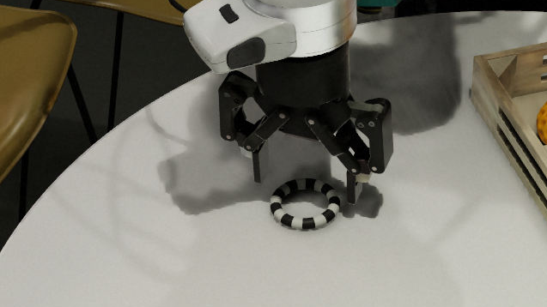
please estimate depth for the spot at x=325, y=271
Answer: 112 centimetres
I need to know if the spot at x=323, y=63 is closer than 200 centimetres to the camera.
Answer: Yes
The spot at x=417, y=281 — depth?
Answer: 111 centimetres
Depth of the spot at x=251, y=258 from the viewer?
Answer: 114 centimetres
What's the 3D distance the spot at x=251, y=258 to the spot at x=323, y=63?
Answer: 19 centimetres
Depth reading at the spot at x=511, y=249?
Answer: 113 centimetres
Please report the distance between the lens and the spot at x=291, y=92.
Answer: 106 centimetres
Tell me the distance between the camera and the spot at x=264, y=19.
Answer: 101 centimetres
